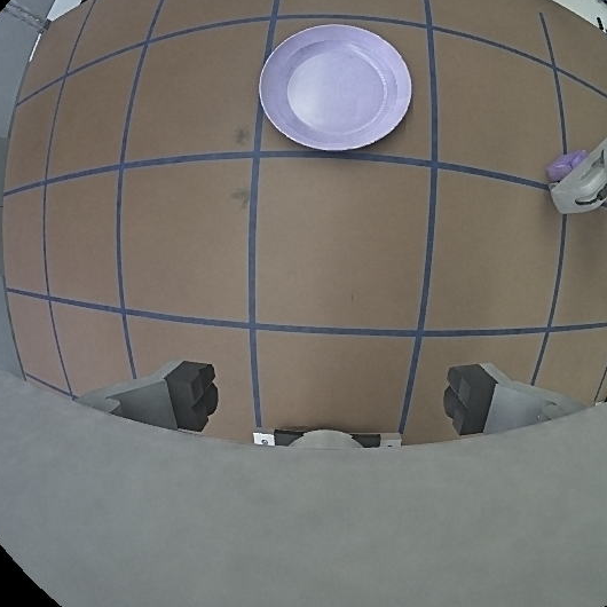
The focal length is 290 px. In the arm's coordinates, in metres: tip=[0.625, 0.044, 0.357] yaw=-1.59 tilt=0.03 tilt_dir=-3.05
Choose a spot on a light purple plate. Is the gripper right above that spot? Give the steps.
Light purple plate: pixel (297, 92)
Spot straight below the gripper: (333, 265)
Offset right in the picture ≈ -0.053 m
Offset up in the picture ≈ 0.246 m
Picture right, in the arm's axes = (cos(yaw), sin(yaw)) = (cos(-1.59), sin(-1.59)) = (-0.019, -1.000)
Picture up, in the arm's axes = (-sin(yaw), cos(yaw)) = (1.000, -0.019)
Move = offset right × picture right + offset up × picture up = -0.053 × (-0.019, -1.000) + 0.246 × (1.000, -0.019) = (0.247, 0.048) m
Target = tip + move = (0.625, 0.044) + (0.247, 0.048) = (0.872, 0.092) m
Distance to move = √(0.247² + 0.048²) = 0.252 m
Lined up (within 0.02 m)? 0.252 ≥ 0.02, so no
